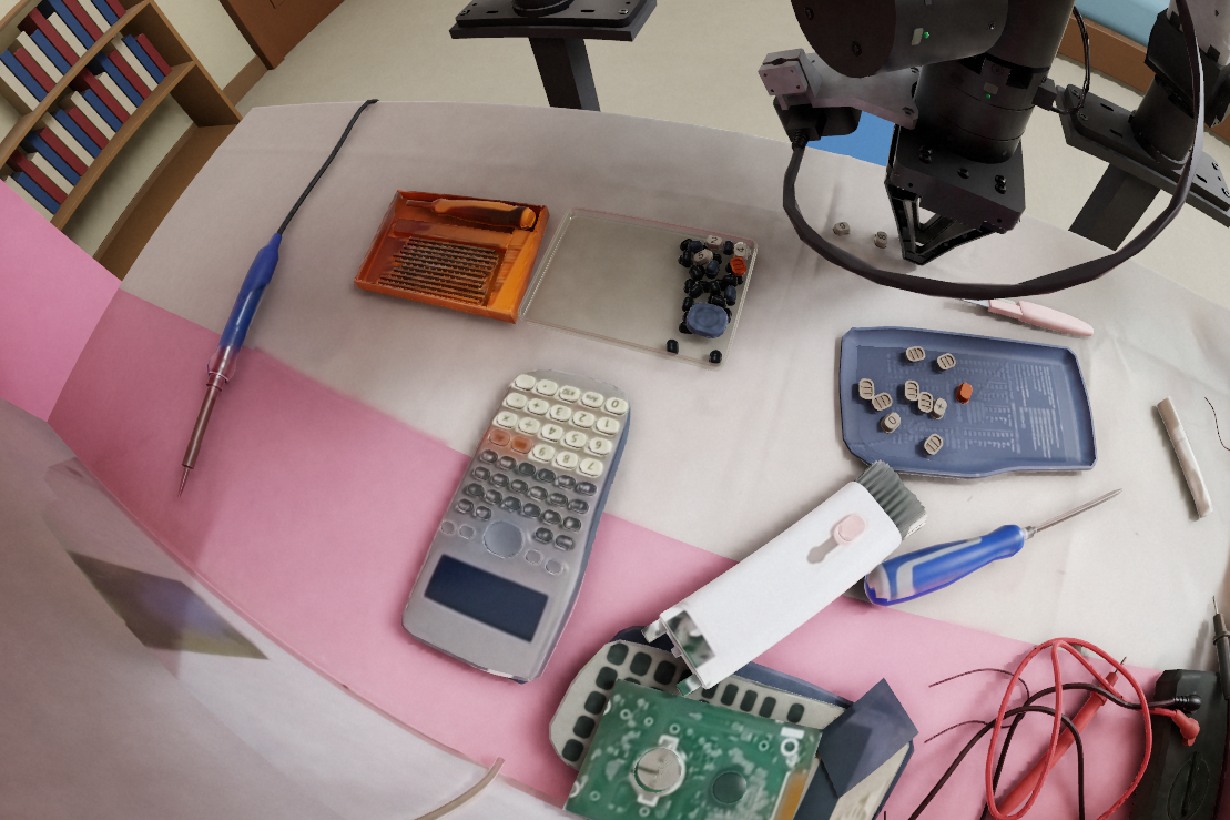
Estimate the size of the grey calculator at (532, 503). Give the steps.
Real size ≈ 16.0 cm
Endpoints: (465, 663), (586, 376)
Size in pixels = √((586 − 465)² + (663 − 376)²) = 311 px
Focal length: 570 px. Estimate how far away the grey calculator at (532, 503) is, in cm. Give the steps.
Depth = focal length × real size ÷ size in pixels = 570 × 16.0 ÷ 311 = 29.3 cm
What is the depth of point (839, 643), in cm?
22.7
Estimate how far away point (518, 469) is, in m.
0.289
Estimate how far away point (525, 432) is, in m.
0.297
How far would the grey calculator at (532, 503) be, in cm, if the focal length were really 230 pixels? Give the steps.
Depth = focal length × real size ÷ size in pixels = 230 × 16.0 ÷ 311 = 11.8 cm
